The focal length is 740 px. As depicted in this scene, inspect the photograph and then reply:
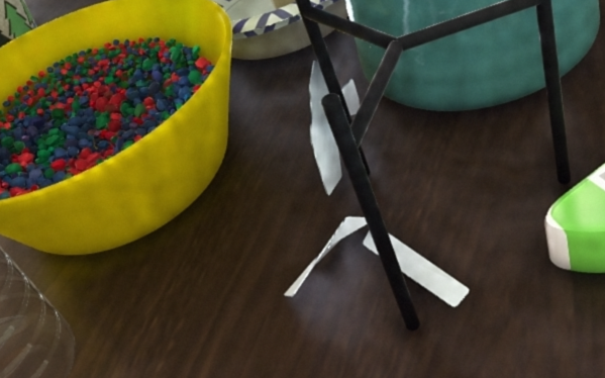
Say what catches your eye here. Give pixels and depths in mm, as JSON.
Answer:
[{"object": "yellow bowl", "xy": [61, 97], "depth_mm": 443}]

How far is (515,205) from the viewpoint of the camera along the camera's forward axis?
31.5cm

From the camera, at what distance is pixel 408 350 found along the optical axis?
0.915 feet

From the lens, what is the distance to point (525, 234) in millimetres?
301

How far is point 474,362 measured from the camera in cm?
26.5

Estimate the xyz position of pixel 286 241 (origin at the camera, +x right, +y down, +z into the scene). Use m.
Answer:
(-0.007, 0.024, 0.346)

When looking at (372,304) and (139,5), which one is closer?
(372,304)

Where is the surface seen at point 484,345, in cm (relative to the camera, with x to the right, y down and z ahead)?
(6.8, 5.8, 26.9)

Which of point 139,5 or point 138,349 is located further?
point 139,5

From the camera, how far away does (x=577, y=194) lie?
27.3 centimetres

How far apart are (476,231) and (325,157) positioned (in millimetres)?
78

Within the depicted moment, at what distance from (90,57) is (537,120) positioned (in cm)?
26.4

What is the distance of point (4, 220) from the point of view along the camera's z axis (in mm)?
336

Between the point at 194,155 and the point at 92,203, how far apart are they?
0.05m

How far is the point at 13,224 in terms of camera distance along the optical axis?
341mm

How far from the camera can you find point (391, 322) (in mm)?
291

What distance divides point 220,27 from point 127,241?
11.9cm

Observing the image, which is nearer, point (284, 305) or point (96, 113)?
point (284, 305)
